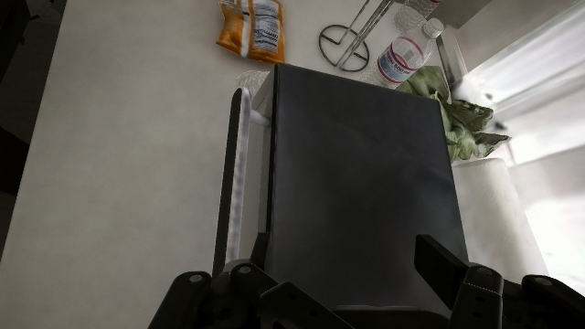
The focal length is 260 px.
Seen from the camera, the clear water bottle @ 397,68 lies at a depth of 430 millimeters.
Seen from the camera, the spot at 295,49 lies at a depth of 539 millimeters.
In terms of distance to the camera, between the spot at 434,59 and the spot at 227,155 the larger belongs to the spot at 434,59.
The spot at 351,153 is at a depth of 250 millimeters.
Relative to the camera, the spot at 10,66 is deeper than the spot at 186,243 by 661 millimeters.
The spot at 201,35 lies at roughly 479 millimeters from the camera.
